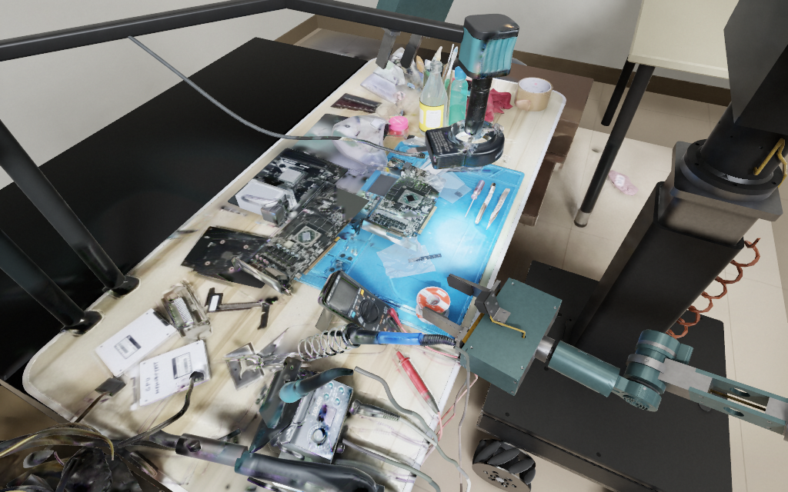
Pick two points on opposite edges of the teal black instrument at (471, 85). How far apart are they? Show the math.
Physical size ≈ 19.8 cm
Edges: (461, 166), (480, 14)
Size in pixels = sqrt((480 - 461)^2 + (166 - 14)^2) = 153 px
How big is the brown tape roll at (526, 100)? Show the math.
Physical size ≈ 8.8 cm
Edges: (516, 90), (550, 98)
Size in pixels = sqrt((550 - 516)^2 + (98 - 90)^2) = 35 px
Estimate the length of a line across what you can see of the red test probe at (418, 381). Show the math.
Physical size ≈ 11.1 cm
Edges: (394, 347), (439, 410)
Size in pixels = sqrt((439 - 394)^2 + (410 - 347)^2) = 77 px
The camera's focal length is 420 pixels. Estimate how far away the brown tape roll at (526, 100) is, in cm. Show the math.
Depth = focal length * physical size / size in pixels = 420 * 8.8 / 35 = 105.6 cm
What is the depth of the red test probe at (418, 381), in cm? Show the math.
Depth = focal length * physical size / size in pixels = 420 * 11.1 / 77 = 60.5 cm
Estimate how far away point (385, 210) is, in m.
0.84
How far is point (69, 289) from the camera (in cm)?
76.7
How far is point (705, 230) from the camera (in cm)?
70.7
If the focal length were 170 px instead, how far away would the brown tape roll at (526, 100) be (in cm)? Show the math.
Depth = focal length * physical size / size in pixels = 170 * 8.8 / 35 = 42.7 cm
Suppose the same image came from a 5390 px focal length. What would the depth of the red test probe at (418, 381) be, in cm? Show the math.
Depth = focal length * physical size / size in pixels = 5390 * 11.1 / 77 = 777.0 cm
